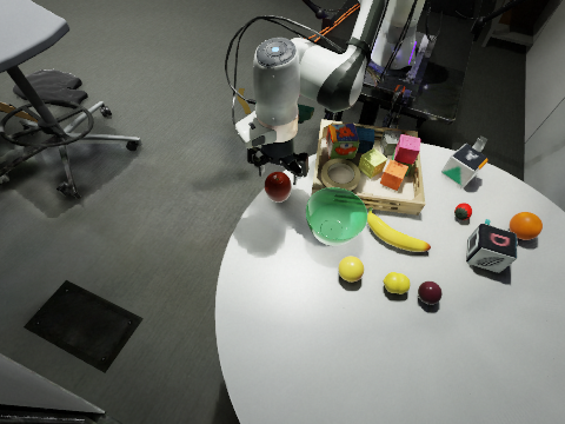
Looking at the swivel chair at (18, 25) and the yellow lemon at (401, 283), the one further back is the swivel chair.
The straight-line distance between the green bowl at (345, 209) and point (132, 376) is 1104 millimetres.
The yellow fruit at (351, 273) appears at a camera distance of 712 millimetres.
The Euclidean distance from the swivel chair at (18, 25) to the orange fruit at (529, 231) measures 2040 millimetres.
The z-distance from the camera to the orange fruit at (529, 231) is 774 millimetres.
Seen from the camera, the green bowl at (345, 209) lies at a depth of 833 millimetres.
